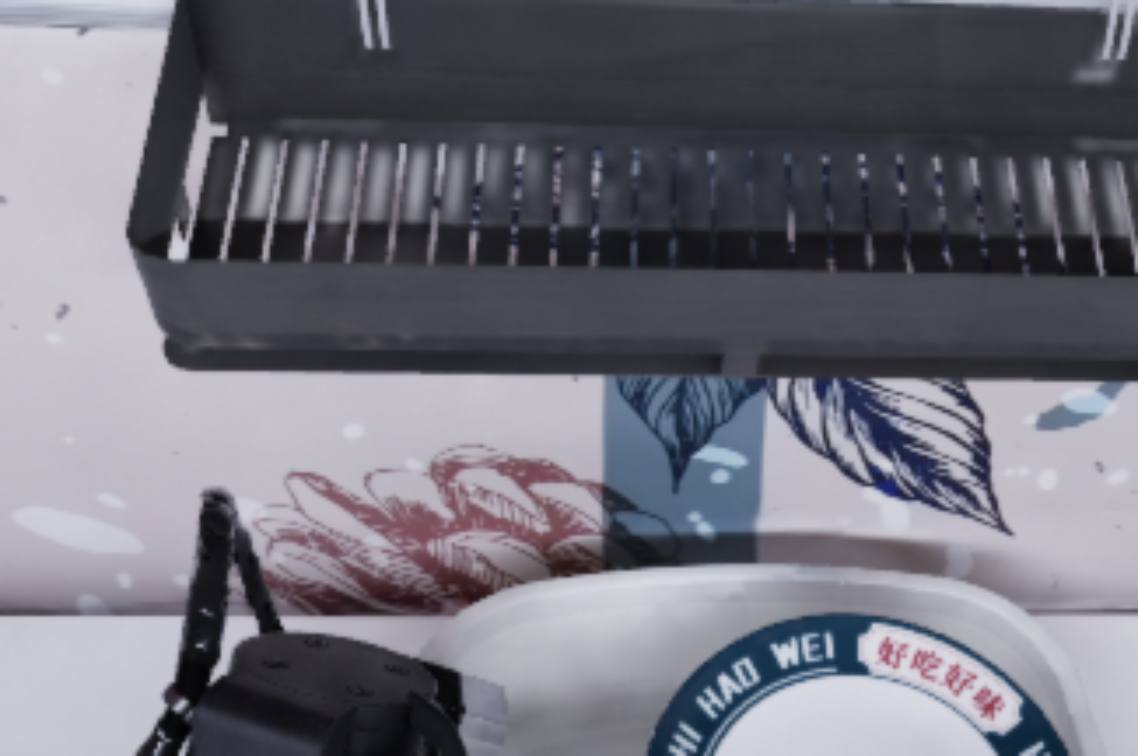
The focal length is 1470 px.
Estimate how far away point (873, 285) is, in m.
0.475
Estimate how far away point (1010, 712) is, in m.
0.624
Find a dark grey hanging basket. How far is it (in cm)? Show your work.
Position in the image: (593, 323)
Edge pixels: (728, 377), (738, 0)
Size in pixels = √((738 - 728)² + (377 - 0)²) = 377 px
Physical size ≈ 13.6 cm
Distance from the camera = focal length × physical size / size in pixels = 1470 × 13.6 / 377 = 53.0 cm
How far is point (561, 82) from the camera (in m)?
0.546
